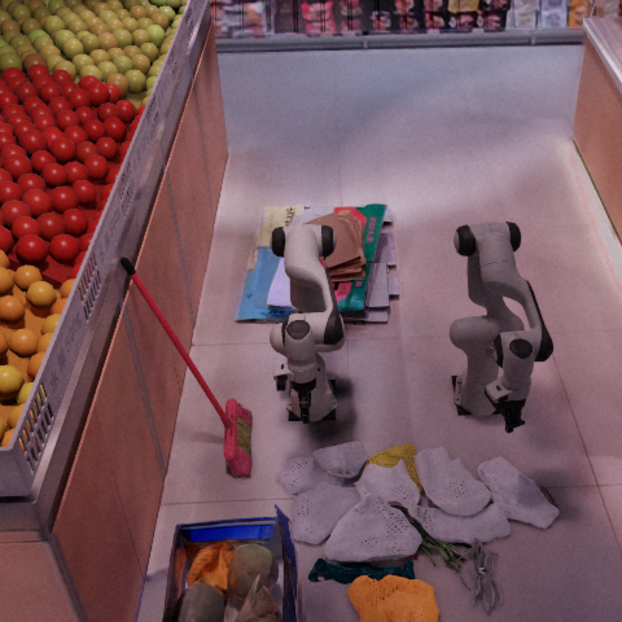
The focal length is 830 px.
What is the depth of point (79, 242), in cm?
230.1
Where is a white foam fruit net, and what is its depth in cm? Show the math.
Location: (539, 516)
Opposite edges: (485, 461), (545, 527)
Apparent span = √((545 - 485)² + (527 - 461)²) = 89 px
Actual span ≈ 30.1 cm
Distance = focal length · actual span / apparent span = 830 · 30.1 / 89 = 280.7 cm
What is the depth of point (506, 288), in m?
2.558
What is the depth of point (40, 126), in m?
2.609
